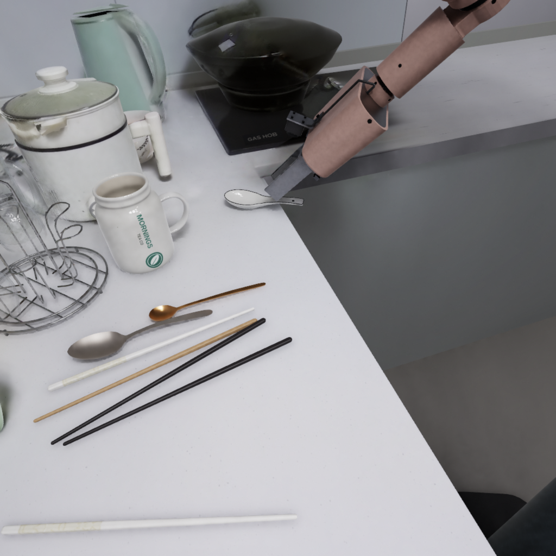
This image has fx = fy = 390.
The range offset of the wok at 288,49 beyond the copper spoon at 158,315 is 15.1 in.
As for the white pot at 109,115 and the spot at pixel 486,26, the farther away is the spot at pixel 486,26.
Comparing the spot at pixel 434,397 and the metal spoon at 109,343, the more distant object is the spot at pixel 434,397.
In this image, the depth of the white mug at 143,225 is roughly 18.7 in.
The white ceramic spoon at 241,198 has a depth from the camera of 25.2 in.
